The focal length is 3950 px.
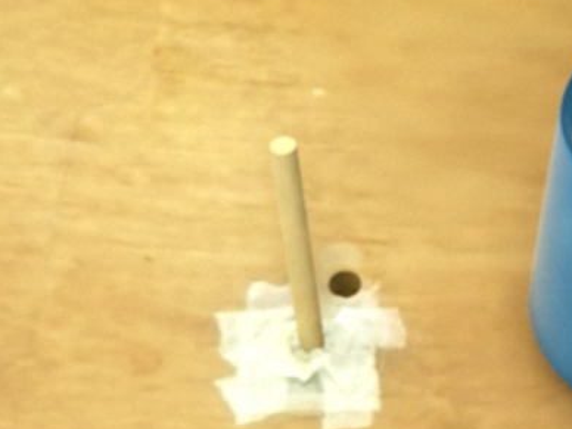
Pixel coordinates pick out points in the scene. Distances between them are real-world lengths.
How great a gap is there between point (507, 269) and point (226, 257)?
0.247 ft

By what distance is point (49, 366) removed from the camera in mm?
1035

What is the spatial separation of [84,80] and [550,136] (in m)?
0.130

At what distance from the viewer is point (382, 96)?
3.528 ft

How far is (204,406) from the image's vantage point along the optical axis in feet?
3.358

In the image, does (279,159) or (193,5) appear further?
(193,5)

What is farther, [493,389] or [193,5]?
[193,5]

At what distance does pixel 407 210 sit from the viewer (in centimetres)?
105.3

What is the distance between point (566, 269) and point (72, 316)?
0.140m

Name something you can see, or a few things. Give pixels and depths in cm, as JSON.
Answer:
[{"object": "wooden stick", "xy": [288, 363], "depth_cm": 102.4}]

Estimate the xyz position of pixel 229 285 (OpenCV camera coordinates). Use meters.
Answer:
(-0.015, 0.019, 1.045)

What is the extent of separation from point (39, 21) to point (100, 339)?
0.359ft

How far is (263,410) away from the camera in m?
1.021

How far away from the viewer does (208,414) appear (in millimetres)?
1022

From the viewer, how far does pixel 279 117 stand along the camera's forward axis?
1.075 m

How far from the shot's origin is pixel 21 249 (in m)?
1.058

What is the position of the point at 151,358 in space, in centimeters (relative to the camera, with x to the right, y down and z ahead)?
(-3.5, 3.8, 103.4)
